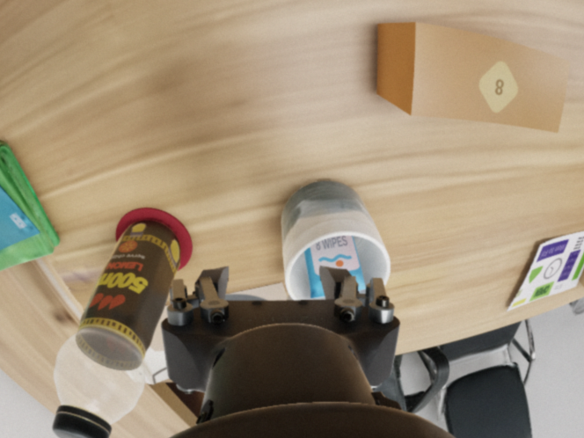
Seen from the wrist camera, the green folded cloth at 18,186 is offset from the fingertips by 0.280 m to the left.
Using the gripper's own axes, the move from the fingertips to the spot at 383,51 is 0.091 m to the right, 0.175 m up and 0.022 m forward.
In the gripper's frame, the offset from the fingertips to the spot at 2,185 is 0.296 m to the left, 0.073 m up and 0.056 m forward.
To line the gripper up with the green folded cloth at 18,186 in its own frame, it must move 0.070 m up.
